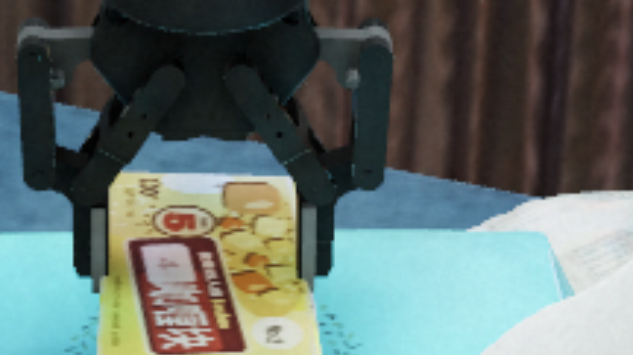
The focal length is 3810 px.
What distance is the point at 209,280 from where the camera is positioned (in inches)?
55.87

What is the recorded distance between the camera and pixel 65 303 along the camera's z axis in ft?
4.82

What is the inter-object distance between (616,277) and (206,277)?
1.966ft

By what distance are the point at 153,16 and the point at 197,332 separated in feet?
0.39

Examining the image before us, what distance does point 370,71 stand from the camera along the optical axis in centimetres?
138.4

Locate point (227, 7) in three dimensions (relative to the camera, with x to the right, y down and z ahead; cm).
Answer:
(-3.2, -6.0, 134.2)

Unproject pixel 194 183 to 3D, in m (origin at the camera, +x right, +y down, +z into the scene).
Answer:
(-0.048, 0.002, 1.487)

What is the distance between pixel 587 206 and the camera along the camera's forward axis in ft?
5.45

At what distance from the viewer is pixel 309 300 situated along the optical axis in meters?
1.41

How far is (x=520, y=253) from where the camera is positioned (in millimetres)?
1511

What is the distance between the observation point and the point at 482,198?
1790 mm

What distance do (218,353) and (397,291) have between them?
12.7 cm

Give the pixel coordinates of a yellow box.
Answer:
[168, 315]

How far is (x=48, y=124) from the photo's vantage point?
54.63 inches
